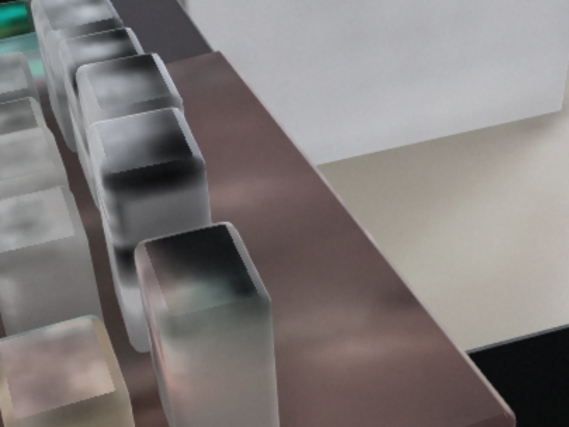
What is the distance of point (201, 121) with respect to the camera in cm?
29.1

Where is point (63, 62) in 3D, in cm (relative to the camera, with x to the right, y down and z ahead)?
(-5.1, -3.5, 25.1)

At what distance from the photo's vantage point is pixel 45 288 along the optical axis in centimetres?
20.5

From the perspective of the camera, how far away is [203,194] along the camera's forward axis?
20.3 cm

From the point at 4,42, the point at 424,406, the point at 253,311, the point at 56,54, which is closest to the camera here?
the point at 253,311

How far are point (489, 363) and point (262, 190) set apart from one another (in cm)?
37.3

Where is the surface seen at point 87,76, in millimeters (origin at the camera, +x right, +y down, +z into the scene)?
(-41, -28, 225)

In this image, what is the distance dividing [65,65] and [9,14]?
94mm

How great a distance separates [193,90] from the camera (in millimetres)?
304

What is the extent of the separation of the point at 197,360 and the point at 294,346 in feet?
0.147

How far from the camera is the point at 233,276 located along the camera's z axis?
7.25 inches

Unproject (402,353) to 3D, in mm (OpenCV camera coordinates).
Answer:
(23, 28, 220)

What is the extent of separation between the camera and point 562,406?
582 mm

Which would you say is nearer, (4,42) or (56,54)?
(56,54)

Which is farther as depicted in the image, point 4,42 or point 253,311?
point 4,42

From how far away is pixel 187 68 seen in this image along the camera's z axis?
1.029ft

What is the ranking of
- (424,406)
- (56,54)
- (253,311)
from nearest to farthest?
(253,311) → (424,406) → (56,54)

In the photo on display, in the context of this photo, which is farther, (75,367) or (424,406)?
(424,406)

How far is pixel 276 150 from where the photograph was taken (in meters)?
0.278

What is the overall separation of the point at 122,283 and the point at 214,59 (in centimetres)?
12.2

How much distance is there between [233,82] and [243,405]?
0.135m

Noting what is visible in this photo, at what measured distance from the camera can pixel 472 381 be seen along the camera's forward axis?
0.214 meters

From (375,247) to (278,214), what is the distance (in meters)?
0.026
